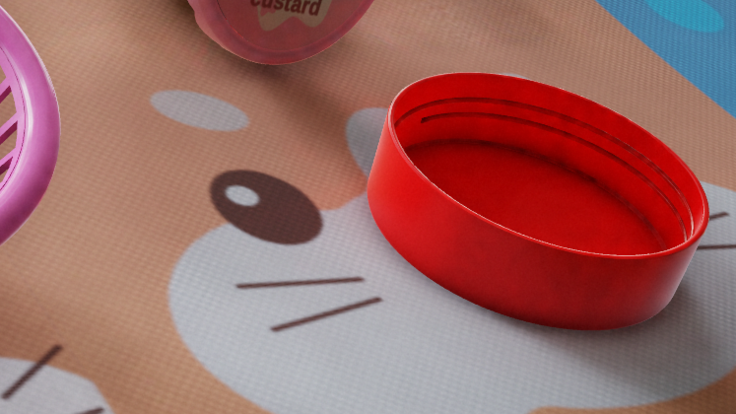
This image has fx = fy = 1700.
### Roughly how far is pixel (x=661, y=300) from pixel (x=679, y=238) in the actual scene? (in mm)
22

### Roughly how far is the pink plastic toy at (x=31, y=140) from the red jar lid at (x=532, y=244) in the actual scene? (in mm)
93

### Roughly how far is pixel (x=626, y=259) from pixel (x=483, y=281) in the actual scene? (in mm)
26

